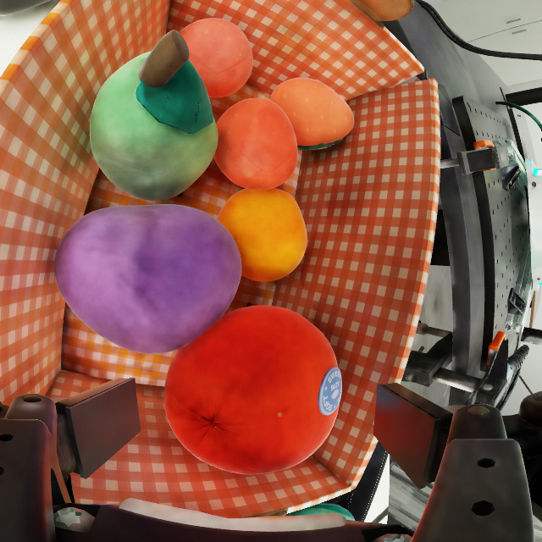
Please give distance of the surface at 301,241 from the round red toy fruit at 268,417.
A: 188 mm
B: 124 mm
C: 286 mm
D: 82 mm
D
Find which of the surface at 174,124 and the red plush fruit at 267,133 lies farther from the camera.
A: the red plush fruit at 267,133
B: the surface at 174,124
A
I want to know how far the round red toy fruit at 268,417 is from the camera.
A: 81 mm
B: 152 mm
A
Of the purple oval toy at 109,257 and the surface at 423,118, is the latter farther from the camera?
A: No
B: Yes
B
